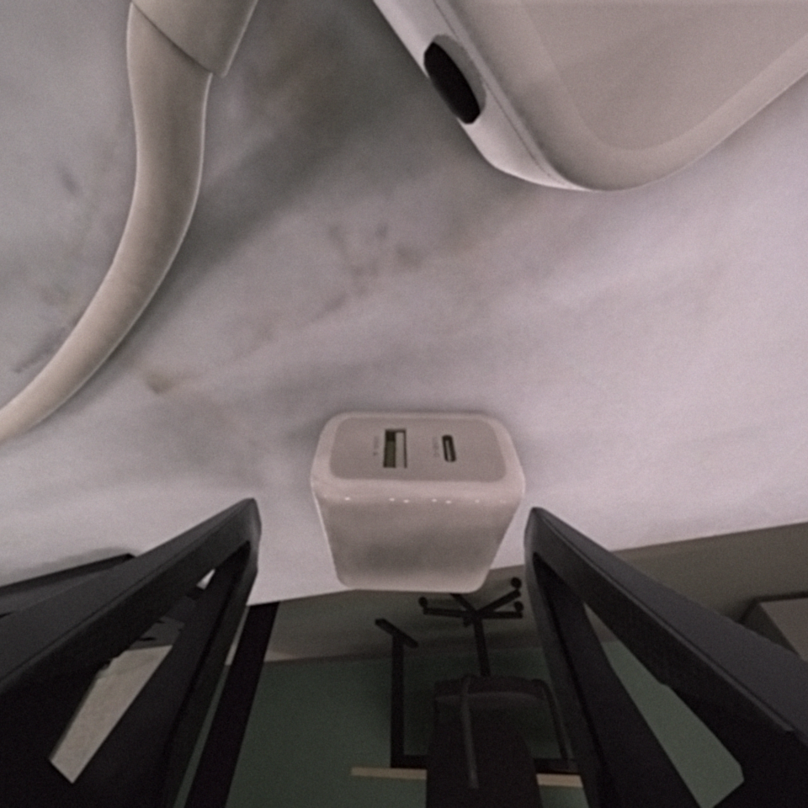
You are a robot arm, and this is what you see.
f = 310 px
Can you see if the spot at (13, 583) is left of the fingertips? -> yes
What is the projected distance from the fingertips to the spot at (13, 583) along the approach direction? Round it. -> 0.04 m
